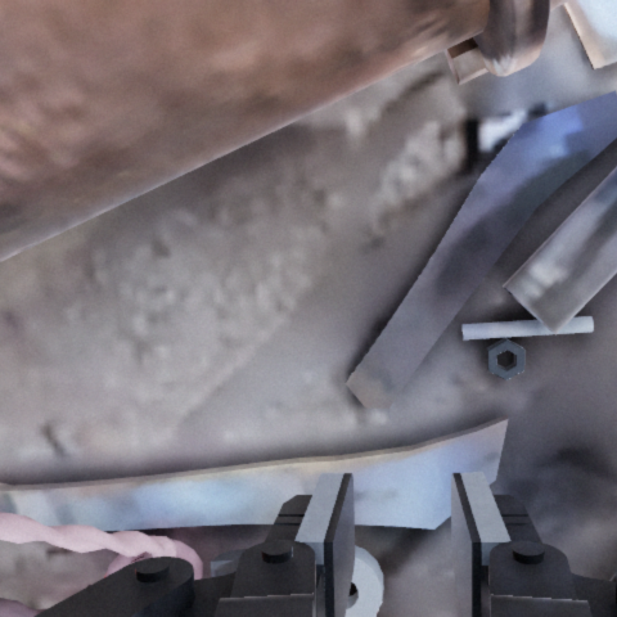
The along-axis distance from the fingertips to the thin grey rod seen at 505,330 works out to 125 millimeters.
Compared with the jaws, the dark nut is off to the right.
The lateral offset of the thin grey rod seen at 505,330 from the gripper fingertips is 40 millimeters to the right.
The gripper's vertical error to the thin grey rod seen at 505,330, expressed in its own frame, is 24 millimeters up.
